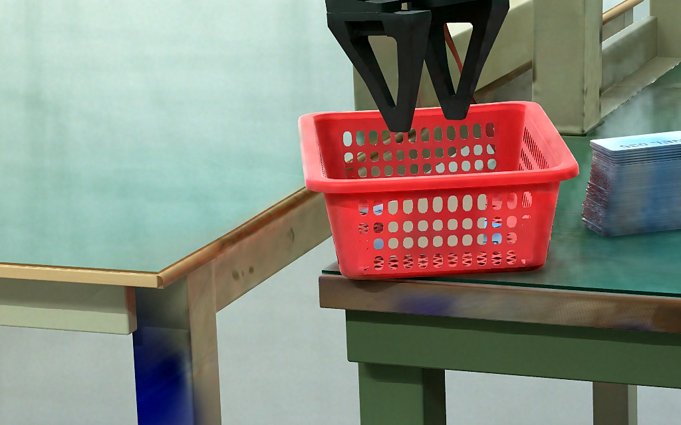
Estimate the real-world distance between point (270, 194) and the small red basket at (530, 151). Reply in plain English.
Roughly 0.21 m in a straight line.
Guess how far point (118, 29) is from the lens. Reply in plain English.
Somewhere near 2.34 m.
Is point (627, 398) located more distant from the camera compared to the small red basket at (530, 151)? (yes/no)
Yes
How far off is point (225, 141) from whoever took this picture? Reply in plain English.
Somewhere near 1.76 m.
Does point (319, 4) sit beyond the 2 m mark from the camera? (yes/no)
Yes
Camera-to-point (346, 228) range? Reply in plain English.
About 1.32 m.
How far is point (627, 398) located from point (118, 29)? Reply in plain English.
Estimated: 0.67 m.
